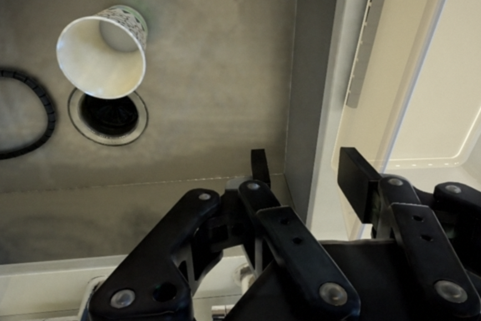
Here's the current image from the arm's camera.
Q1. What translation, sideways and vertical only, points the jaws at the paper cup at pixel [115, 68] (centimeters)? No need to be exact.
A1. left 18, then up 1

Q2. I'm the arm. In my wrist camera, how far is the spot at pixel [119, 214] above or below where I'm pointing (centimeters)? No need to be exact.
A2. down 22

Q3. Measure the sideways offset of the black cable wrap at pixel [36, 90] from the jaws. Give it in centimeters. No need to be exact.
A3. left 31

Q4. From fingertips to the spot at pixel [154, 110], what's the distance (centimeters)? No need to be exact. Digits only.
A4. 37

Q5. For alignment with the spot at pixel [119, 214], what lateral step should the arm take (centimeters)? No need to be exact.
A5. left 22

